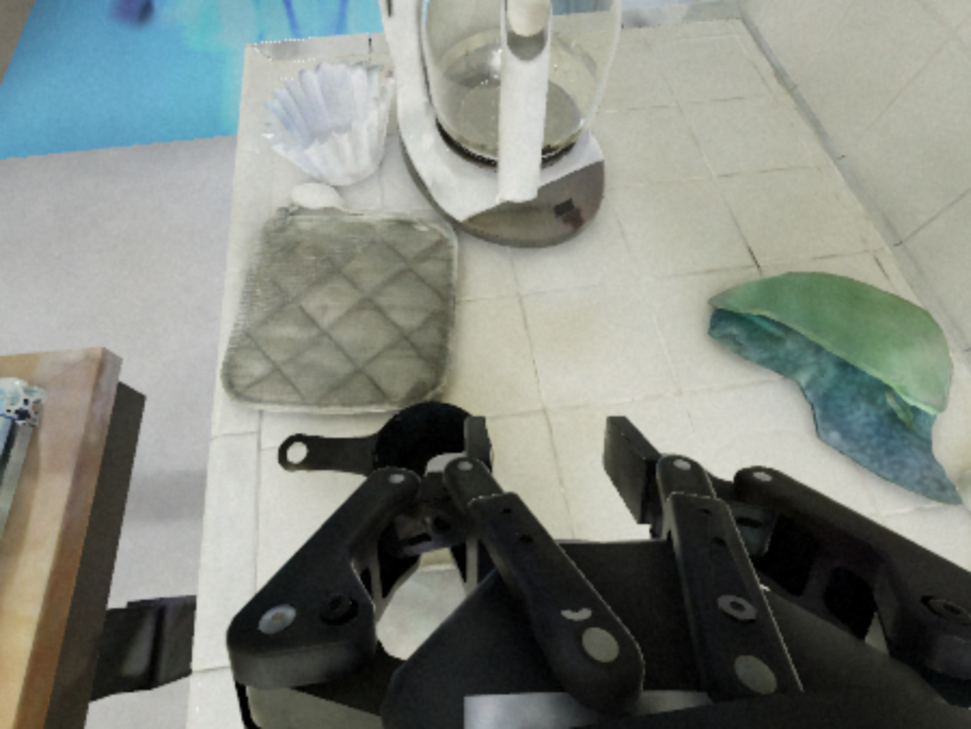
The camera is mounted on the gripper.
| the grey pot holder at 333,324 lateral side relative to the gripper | left |
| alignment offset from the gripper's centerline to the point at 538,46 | right 1 inch, up 7 inches |
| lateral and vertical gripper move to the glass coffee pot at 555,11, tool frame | right 1 inch, up 8 inches |
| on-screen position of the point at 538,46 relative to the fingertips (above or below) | above |
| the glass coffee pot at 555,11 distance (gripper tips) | 11 inches |
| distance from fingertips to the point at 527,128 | 8 inches |
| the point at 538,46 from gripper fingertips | 9 inches |
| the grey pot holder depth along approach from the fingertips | 9 inches |
